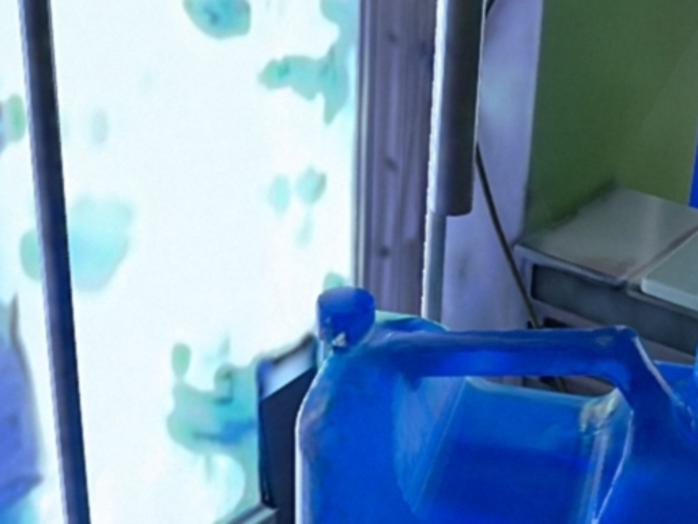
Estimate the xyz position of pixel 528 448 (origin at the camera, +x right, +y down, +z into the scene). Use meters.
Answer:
(0.100, 0.104, 0.786)

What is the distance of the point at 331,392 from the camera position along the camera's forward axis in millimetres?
732

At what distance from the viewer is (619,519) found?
68.3 cm

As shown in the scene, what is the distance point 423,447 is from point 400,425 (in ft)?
0.10

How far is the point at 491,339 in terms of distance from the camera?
0.74m

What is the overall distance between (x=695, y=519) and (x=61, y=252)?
1.061 feet

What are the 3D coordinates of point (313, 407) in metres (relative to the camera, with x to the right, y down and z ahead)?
(-0.018, 0.075, 0.728)

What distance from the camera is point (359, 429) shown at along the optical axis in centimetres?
71.8

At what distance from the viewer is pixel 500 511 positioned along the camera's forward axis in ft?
2.40

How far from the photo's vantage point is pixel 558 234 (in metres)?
1.17

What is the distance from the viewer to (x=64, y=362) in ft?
2.07

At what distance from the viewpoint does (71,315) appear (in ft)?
2.05
